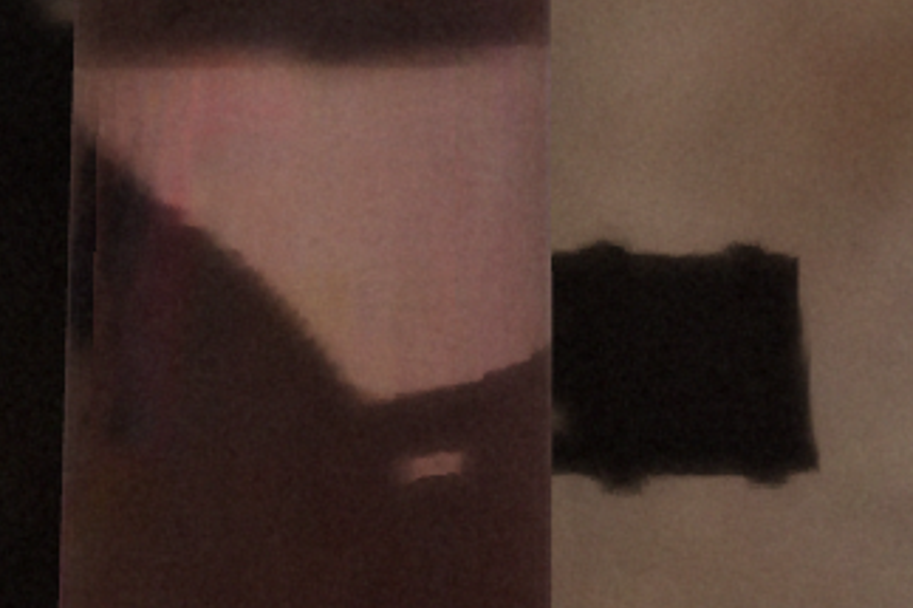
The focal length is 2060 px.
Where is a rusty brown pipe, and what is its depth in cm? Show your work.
Location: (374, 46)
Edges: (65, 394), (551, 391)
Size in pixels = √((551 − 65)² + (394 − 391)²) = 486 px
Real size ≈ 4.1 cm
Distance = focal length × real size / size in pixels = 2060 × 4.1 / 486 = 17.4 cm
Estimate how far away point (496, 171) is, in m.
0.18
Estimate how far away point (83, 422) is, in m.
0.17
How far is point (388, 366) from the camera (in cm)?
16.8
